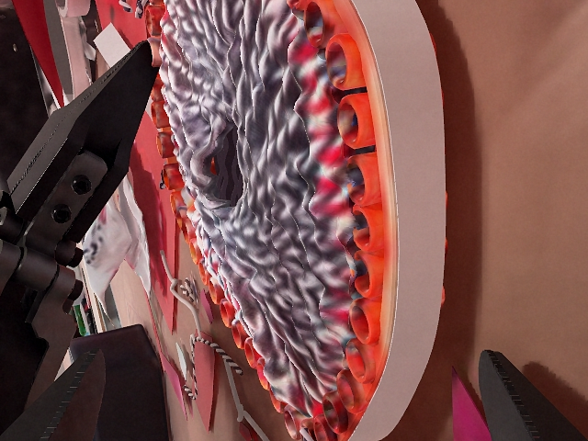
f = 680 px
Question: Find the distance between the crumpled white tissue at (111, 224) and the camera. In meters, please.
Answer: About 0.36 meters.

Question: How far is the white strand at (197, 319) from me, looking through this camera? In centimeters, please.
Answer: About 31 centimeters.

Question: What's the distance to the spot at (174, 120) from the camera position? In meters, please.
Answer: About 0.18 meters.

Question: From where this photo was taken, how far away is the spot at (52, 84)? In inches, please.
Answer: About 17 inches.

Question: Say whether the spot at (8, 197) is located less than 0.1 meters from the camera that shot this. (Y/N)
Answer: N.

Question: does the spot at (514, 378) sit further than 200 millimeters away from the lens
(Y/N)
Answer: N.

